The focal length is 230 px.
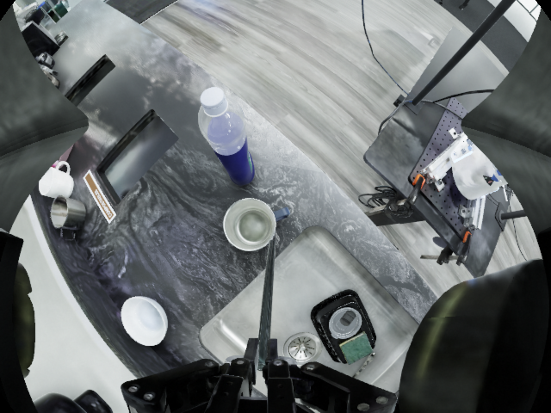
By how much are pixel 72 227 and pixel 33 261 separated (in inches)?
6.45

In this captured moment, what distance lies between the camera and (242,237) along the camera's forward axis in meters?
0.458

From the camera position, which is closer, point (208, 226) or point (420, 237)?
point (208, 226)

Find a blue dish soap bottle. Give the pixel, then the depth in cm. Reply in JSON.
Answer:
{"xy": [234, 159], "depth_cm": 33.4}

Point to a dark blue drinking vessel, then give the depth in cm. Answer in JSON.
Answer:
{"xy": [246, 227], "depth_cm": 45.8}

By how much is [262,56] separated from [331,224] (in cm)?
164.1

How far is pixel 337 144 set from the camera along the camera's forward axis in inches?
56.54

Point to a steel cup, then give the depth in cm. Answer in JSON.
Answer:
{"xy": [59, 214], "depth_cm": 43.2}

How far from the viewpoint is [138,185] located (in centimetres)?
48.9

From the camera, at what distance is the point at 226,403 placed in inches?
2.65

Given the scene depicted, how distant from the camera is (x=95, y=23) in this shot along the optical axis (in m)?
0.606

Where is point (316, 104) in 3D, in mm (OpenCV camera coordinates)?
(287, -715, 1479)

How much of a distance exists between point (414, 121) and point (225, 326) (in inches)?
32.89

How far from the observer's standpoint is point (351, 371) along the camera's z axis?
558mm

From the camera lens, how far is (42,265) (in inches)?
12.12

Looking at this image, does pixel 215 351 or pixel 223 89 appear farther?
pixel 223 89

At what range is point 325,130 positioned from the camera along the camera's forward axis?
1.449m

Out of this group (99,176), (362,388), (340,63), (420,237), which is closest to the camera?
(362,388)

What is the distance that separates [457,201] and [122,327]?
0.972 m

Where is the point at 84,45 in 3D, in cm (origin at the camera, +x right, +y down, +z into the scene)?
(-85.4, -72.3, 58.1)
